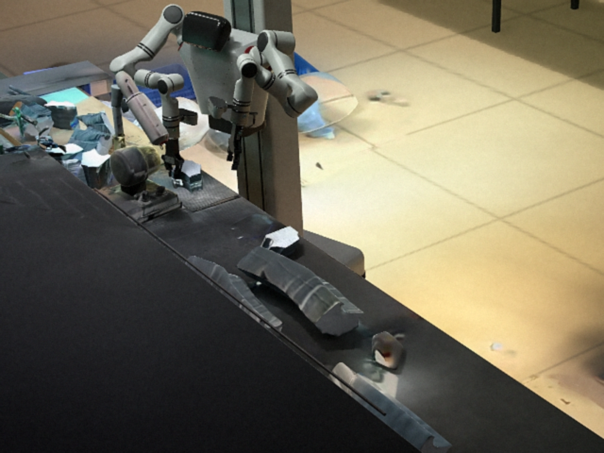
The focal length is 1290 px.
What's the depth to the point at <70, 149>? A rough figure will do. 4.6 metres.
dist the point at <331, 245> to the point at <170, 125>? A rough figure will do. 0.9 metres.
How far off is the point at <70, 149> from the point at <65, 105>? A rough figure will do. 0.4 metres.
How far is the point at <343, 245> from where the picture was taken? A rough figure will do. 5.0 metres.
